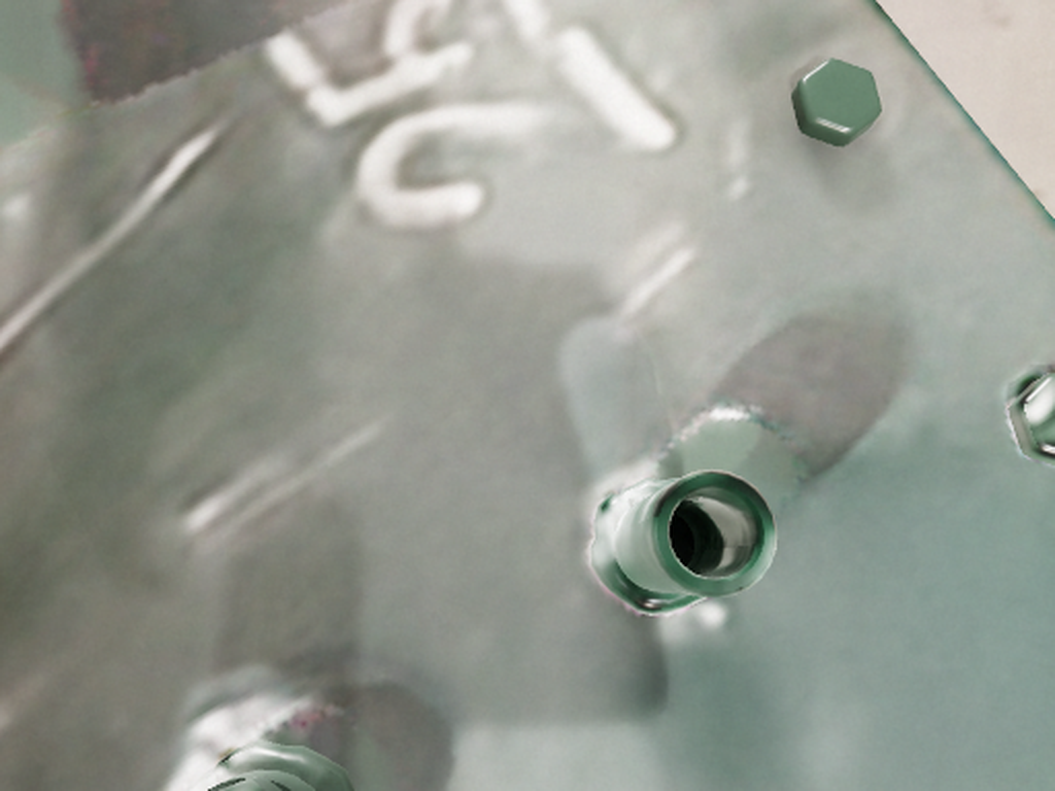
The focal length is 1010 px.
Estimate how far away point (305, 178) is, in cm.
19.9
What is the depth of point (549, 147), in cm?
20.2
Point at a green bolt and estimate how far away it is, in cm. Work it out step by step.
Position in the image: (839, 114)
Edge pixels: (799, 129), (873, 74)
Apparent span = √((873 − 799)² + (129 − 74)²) = 92 px
Physical span ≈ 1.8 cm
Distance from the camera = focal length × physical span / apparent span = 1010 × 1.8 / 92 = 19.8 cm
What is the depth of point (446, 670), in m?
0.176
